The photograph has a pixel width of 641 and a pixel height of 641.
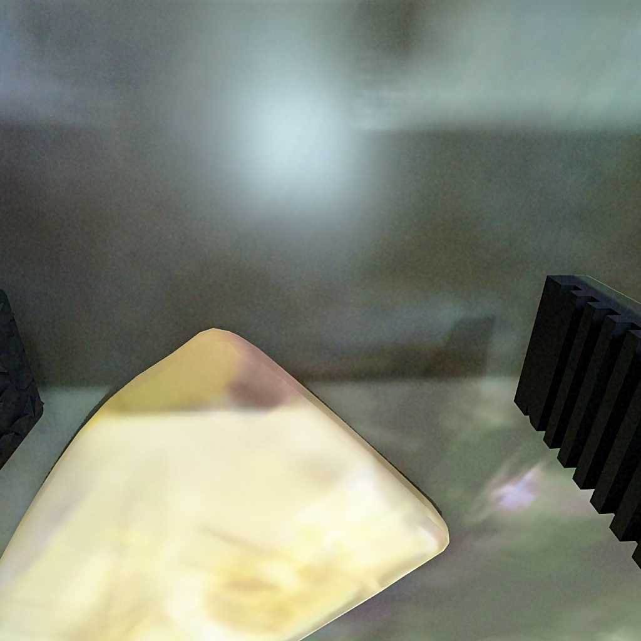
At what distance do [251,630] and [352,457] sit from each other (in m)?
0.06

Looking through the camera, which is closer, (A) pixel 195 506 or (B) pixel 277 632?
(A) pixel 195 506

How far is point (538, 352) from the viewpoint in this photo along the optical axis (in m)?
0.07

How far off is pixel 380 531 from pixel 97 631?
0.08 m

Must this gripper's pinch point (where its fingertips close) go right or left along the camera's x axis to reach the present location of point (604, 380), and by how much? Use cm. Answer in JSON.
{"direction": "right", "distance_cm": 4.1}

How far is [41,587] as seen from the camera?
0.10 meters

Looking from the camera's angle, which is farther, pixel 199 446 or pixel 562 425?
pixel 199 446

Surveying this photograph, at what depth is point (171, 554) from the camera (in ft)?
0.33

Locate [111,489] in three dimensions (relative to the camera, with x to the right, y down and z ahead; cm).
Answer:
(-4.3, 3.5, 8.9)

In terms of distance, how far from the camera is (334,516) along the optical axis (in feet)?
0.32

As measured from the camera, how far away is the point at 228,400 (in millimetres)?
82

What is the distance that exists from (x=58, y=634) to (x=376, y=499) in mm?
89

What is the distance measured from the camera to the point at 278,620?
113 millimetres

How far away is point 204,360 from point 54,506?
4.8cm

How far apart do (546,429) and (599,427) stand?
0.01m

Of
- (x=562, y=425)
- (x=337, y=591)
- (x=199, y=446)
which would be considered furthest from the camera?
(x=337, y=591)

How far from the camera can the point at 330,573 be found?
4.19 inches

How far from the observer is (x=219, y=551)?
0.10 metres

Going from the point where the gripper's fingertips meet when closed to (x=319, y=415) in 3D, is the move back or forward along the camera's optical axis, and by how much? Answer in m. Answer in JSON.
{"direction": "forward", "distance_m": 0.018}

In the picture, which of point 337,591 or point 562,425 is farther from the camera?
point 337,591

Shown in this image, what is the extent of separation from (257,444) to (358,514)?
30mm

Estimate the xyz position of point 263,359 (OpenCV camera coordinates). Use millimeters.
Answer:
(-11, 7, 83)

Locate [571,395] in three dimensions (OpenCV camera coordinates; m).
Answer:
(0.036, 0.011, 0.063)

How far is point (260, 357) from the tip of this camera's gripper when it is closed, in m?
0.01

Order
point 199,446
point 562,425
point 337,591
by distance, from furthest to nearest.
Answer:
point 337,591
point 199,446
point 562,425

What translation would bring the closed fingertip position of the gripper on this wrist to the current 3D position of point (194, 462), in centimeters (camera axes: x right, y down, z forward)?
(-2.1, 2.4, 1.8)

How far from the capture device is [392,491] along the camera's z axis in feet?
0.32
